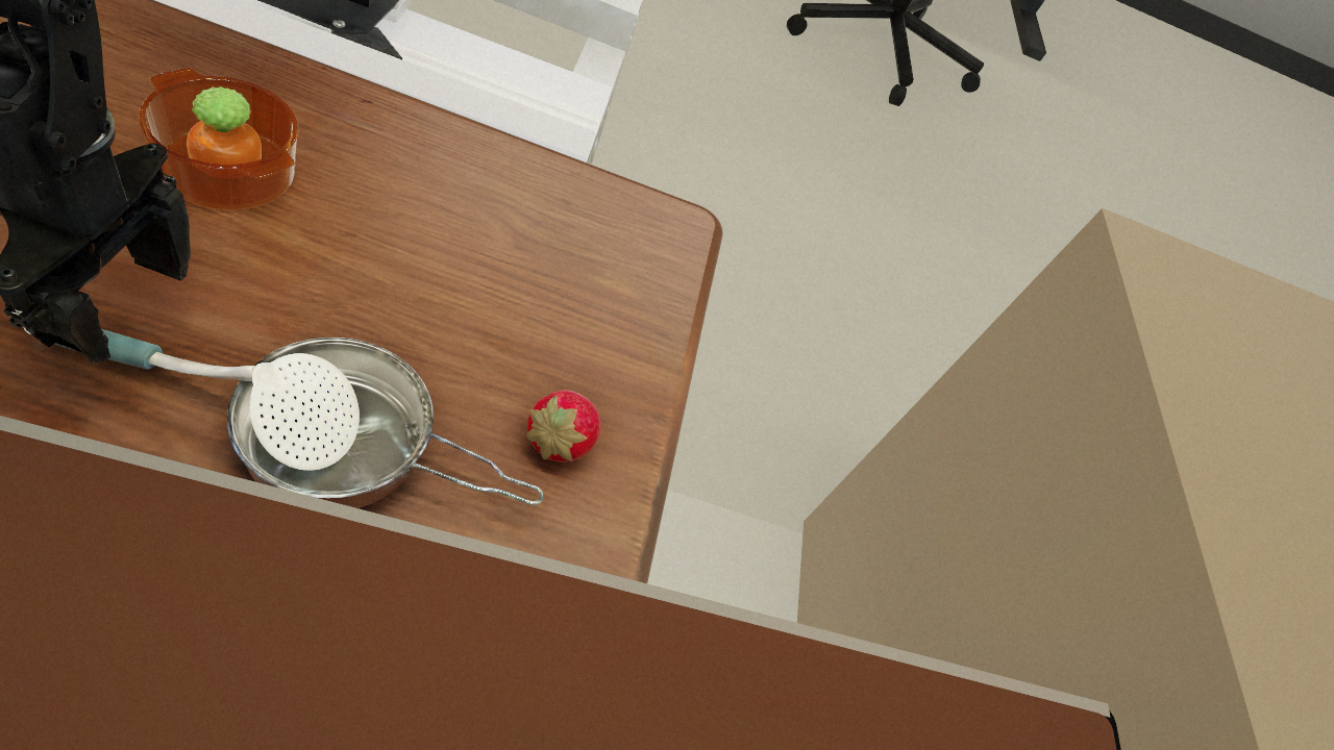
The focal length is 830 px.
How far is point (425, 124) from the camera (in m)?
0.612
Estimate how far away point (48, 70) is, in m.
0.294
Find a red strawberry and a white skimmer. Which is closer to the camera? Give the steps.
Red strawberry: pixel (556, 422), depth ≈ 44.9 cm
White skimmer: pixel (268, 381), depth ≈ 40.6 cm
Comparison: 40.6 < 44.9
Answer: white skimmer
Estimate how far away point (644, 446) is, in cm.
50.1
